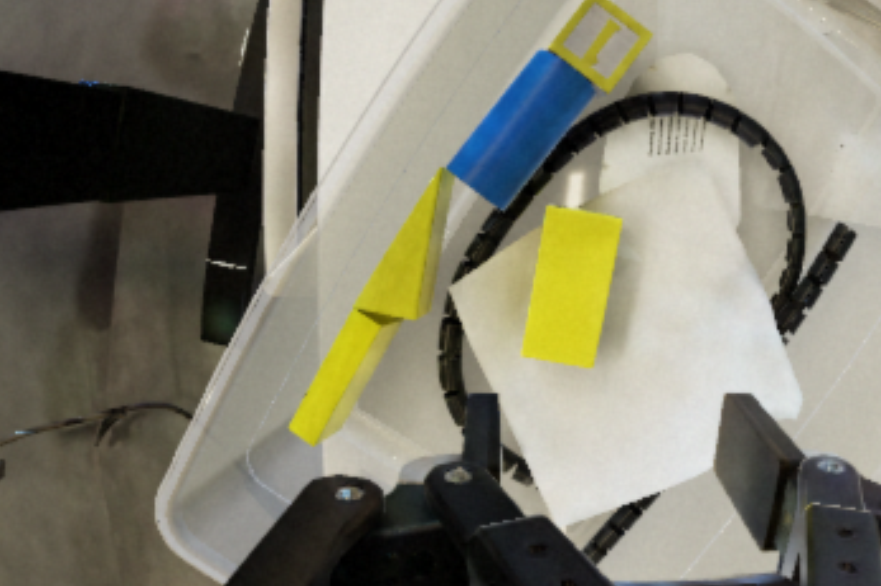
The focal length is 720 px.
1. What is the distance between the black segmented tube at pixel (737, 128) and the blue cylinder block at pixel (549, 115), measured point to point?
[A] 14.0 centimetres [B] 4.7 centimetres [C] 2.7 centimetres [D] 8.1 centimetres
[D]
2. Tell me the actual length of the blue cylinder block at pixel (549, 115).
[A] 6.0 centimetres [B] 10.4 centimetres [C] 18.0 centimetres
[A]
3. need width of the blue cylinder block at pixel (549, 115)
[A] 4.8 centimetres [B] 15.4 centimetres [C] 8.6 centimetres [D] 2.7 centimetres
[D]
